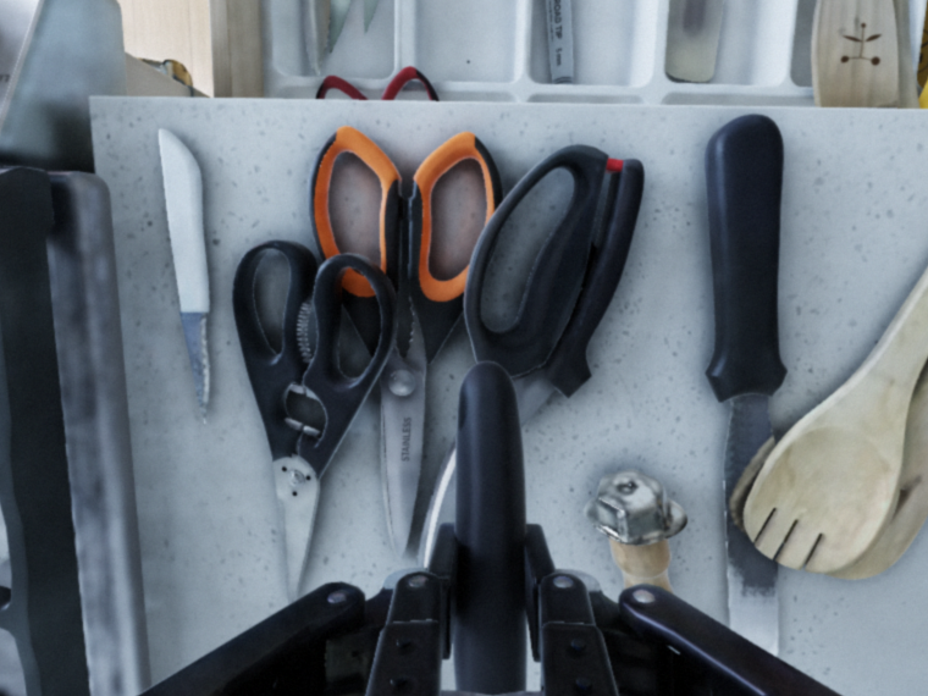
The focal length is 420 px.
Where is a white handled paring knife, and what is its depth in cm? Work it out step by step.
Pixel: (177, 160)
Edges: (177, 138), (207, 402)
Size in the image = √((207 - 177)² + (402 - 138)²) = 266 px
Physical size ≈ 13.1 cm
Depth = focal length · physical size / size in the image = 420 · 13.1 / 266 = 20.7 cm
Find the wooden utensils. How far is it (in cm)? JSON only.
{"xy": [851, 469], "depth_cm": 21.2}
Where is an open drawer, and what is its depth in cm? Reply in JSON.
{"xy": [232, 9], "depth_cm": 26.9}
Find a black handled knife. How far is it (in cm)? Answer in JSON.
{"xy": [738, 193], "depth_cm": 19.0}
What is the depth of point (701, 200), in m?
0.209
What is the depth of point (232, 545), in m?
0.232
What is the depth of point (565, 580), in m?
0.106
